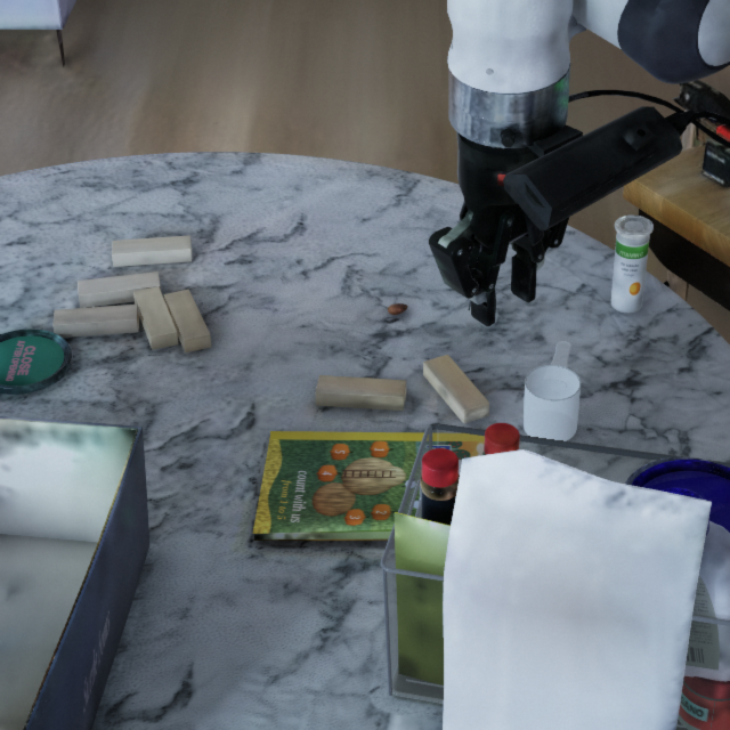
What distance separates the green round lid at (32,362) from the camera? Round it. I'd say 145 cm.
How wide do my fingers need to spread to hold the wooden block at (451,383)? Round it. Best guess: 3 cm.
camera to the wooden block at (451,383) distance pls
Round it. Somewhere near 140 cm.
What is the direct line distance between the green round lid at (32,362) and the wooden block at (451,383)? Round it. ~37 cm
